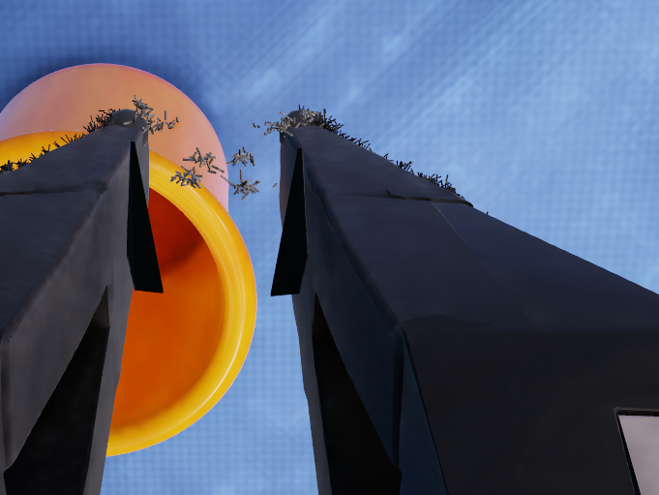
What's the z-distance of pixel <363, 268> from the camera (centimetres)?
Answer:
10.9 cm
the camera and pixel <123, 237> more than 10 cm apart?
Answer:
yes
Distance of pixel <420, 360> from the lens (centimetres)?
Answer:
9.3 cm
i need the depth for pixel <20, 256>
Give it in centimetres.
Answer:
11.1 cm
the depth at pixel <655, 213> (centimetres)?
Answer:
29.2 cm
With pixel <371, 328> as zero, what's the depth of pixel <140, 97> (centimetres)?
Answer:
14.5 cm
